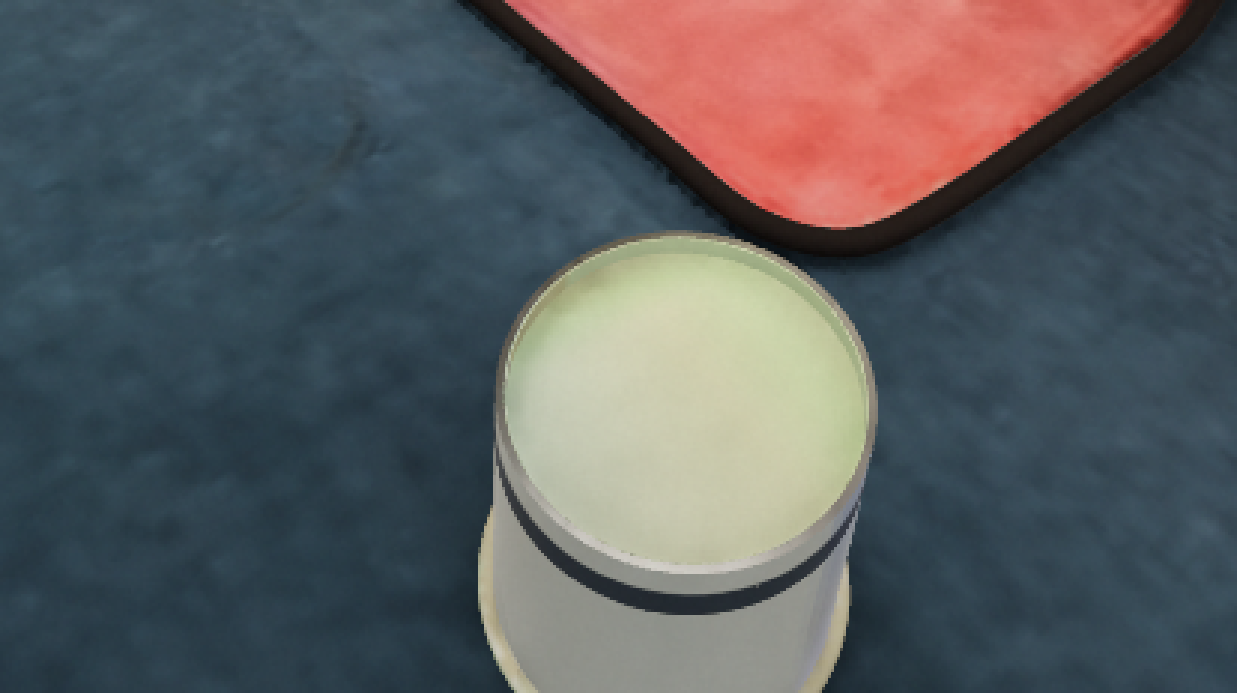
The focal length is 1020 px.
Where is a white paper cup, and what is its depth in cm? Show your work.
Pixel: (706, 515)
Endpoints: (493, 475), (854, 527)
Apparent span = √((854 − 493)² + (527 − 475)²) = 365 px
Real span ≈ 5.3 cm
Distance = focal length × real span / apparent span = 1020 × 5.3 / 365 = 14.8 cm
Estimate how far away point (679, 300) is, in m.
0.165
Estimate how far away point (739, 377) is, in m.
0.156
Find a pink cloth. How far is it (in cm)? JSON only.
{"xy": [882, 40], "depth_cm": 30.7}
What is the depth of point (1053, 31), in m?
0.307
